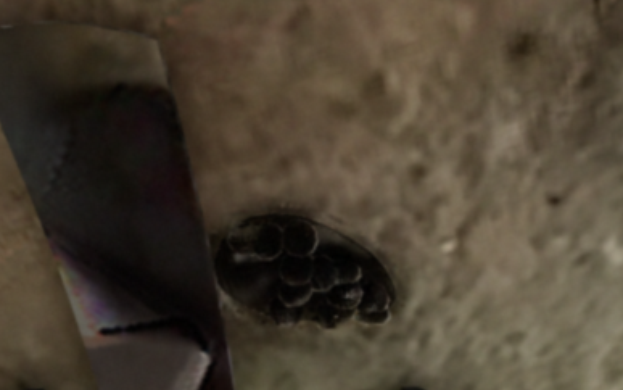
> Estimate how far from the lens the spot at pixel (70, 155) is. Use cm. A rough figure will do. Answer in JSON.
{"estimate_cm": 7}
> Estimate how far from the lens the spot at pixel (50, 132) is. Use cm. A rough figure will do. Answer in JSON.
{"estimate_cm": 7}
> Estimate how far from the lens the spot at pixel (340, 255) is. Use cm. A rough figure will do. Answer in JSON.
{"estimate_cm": 8}
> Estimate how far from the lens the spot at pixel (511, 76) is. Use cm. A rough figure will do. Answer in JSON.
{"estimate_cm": 7}
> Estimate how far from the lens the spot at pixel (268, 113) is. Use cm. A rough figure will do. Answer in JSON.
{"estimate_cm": 7}
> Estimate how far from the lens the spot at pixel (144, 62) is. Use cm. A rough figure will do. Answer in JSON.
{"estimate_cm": 7}
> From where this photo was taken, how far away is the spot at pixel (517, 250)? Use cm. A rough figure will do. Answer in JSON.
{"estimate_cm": 8}
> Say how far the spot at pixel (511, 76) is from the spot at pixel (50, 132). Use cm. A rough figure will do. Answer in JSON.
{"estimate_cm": 5}
